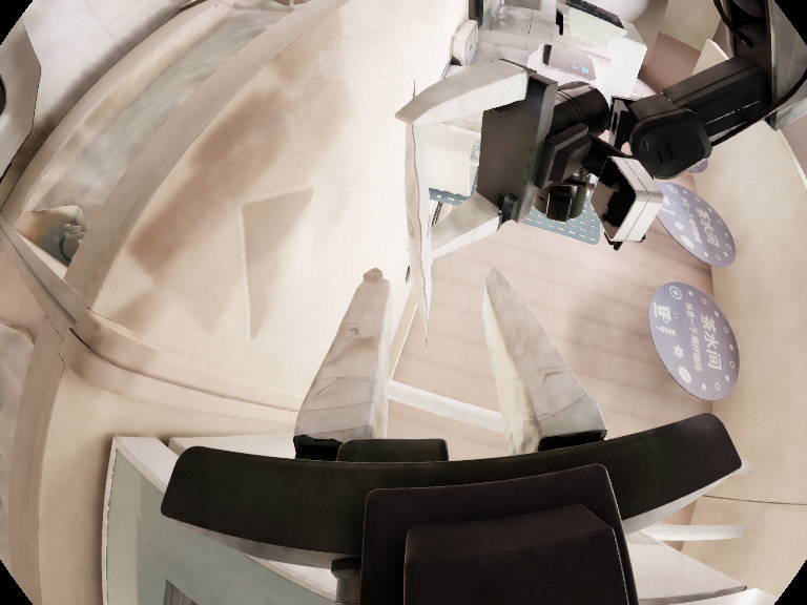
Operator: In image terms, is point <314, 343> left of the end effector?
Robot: yes
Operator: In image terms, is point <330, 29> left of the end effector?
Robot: yes
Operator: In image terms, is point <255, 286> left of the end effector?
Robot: yes
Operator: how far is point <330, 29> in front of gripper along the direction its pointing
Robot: 8.7 inches
